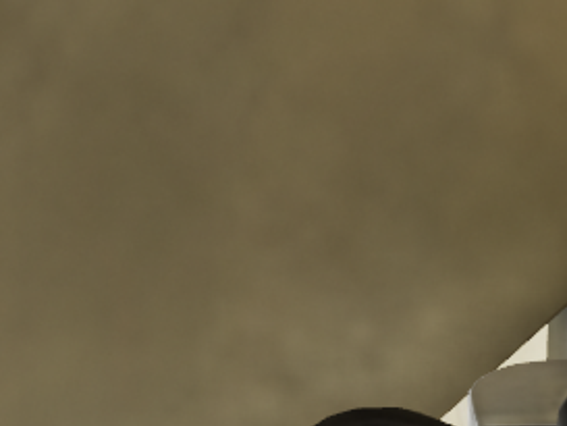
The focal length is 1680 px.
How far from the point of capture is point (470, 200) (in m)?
0.140

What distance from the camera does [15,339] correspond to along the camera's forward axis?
0.132m

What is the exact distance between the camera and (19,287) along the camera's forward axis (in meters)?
0.130

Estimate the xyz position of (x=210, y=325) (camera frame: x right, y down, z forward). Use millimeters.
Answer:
(-6, 9, 138)

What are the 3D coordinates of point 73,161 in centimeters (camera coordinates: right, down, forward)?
(-1.5, -0.4, 12.4)

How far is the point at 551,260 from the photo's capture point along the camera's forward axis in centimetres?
14.7

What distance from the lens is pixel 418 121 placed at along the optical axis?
0.436 ft

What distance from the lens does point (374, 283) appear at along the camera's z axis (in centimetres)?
14.1

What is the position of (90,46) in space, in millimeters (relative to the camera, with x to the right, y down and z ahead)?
(-14, -12, 119)

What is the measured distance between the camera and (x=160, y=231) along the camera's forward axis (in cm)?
13.1

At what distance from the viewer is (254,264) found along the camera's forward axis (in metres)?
0.136

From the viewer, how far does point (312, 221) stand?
135mm
